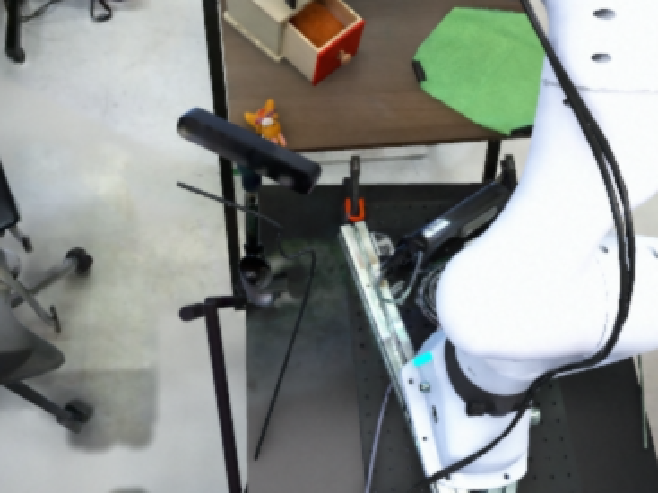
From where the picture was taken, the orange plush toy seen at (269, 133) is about 110.2cm away.
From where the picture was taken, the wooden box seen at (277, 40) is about 114.5cm away.
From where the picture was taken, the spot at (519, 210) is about 53.6cm away.
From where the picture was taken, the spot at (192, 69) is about 204.1cm away.
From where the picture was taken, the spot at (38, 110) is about 193.3cm away.
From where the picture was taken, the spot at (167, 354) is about 166.6cm away.
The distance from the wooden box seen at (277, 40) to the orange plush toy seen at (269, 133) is 18.0cm.
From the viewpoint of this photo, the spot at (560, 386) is 95.9cm away.
